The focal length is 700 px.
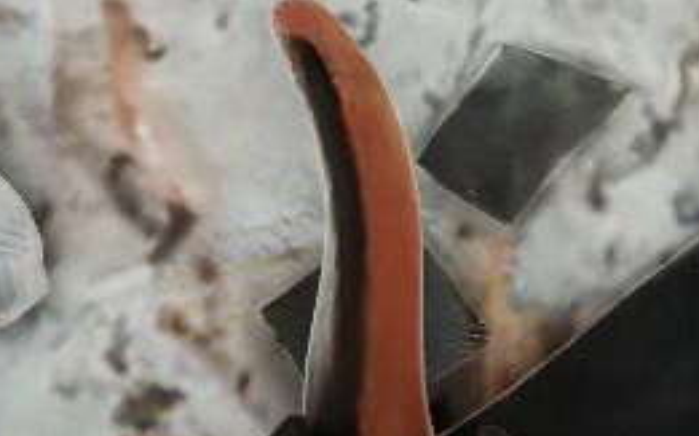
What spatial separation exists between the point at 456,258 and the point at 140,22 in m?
0.090

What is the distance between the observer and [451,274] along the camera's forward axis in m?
0.149

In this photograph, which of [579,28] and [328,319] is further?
[579,28]

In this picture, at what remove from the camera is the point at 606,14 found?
0.160 metres

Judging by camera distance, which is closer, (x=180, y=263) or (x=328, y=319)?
(x=328, y=319)

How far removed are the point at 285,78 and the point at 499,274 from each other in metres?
0.064

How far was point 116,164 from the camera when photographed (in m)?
0.155

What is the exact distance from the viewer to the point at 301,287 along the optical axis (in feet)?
0.475

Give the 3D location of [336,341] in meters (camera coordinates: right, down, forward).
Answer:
(-0.002, 0.018, 0.105)

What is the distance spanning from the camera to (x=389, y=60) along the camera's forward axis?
159 mm

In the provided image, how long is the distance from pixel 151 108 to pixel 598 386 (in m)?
0.110

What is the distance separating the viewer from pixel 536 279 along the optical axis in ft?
0.489

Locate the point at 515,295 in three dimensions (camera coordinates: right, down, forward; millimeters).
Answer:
(35, 16, 148)

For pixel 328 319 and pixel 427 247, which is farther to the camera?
pixel 427 247

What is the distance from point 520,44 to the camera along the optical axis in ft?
0.521

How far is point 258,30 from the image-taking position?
0.527 feet

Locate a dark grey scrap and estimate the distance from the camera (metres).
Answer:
(499, 116), 0.150 metres
